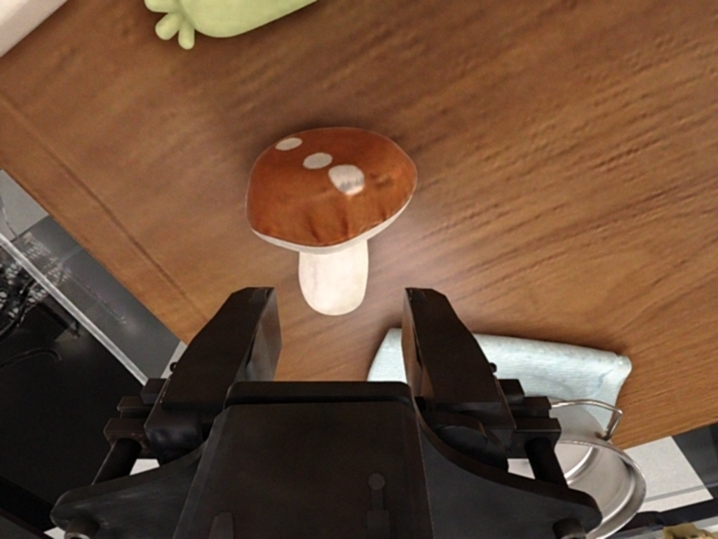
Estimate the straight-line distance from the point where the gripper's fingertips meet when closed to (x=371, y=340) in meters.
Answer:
0.067

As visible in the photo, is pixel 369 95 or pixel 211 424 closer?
pixel 211 424

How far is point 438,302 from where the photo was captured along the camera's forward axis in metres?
0.124

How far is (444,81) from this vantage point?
0.467ft

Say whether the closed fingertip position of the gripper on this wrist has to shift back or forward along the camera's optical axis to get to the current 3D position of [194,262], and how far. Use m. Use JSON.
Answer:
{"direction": "forward", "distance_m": 0.043}

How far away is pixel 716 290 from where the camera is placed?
184 mm

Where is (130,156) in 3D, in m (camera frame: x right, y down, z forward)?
(-0.083, -0.041, 0.158)

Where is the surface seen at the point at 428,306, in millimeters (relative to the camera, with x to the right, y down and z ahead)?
(19, 10, 121)

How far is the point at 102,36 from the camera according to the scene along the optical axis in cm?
13.7

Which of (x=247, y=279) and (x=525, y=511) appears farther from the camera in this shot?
(x=247, y=279)

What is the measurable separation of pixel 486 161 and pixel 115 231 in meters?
0.146

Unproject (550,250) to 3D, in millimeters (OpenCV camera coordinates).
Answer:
(77, -8, 175)

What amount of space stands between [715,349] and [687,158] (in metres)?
0.101

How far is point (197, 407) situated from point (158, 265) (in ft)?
0.357

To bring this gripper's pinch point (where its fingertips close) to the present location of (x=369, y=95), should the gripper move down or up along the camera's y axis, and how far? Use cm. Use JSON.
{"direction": "up", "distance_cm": 7.2}

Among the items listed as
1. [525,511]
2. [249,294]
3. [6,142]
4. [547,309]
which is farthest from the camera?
[547,309]

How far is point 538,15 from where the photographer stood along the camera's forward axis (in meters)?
0.132

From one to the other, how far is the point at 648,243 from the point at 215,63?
17.3cm

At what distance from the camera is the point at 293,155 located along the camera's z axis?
0.127 m

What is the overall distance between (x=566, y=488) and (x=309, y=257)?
0.099 meters

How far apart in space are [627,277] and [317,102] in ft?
0.469

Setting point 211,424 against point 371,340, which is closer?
point 211,424

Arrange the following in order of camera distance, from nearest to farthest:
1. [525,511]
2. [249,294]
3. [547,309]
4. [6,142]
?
[525,511], [249,294], [6,142], [547,309]

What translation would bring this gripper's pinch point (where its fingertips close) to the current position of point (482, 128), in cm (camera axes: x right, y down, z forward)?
(4.8, -6.3, 1.2)

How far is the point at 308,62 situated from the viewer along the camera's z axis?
0.460ft

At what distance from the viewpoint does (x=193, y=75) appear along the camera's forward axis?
0.143 m

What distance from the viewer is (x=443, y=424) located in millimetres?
81
